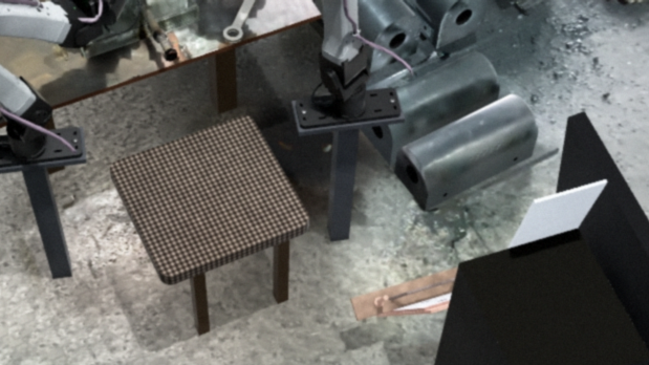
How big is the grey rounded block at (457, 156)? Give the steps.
True span: about 33.4 cm
Edges: (403, 184), (534, 117)
Span in pixels = sqrt((534 - 403)^2 + (184 - 117)^2) = 147 px
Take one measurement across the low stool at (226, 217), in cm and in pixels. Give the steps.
True span: about 31.9 cm
Edges: (149, 256), (292, 186)
Span in pixels = sqrt((292 - 149)^2 + (256 - 186)^2) = 159 px
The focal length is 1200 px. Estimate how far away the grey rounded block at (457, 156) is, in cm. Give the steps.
Distance = focal length * true span / span in pixels = 1200 * 33.4 / 147 = 272.7 cm
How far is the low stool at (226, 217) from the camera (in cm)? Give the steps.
Distance = focal length * true span / span in pixels = 1200 * 31.9 / 159 = 240.8 cm
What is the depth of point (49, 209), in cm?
241.3
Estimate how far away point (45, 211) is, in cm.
241.6
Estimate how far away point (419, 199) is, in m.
2.733
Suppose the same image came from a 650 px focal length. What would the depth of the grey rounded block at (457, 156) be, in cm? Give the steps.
Distance = focal length * true span / span in pixels = 650 * 33.4 / 147 = 147.7 cm
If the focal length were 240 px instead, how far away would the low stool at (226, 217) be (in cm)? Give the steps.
Distance = focal length * true span / span in pixels = 240 * 31.9 / 159 = 48.2 cm
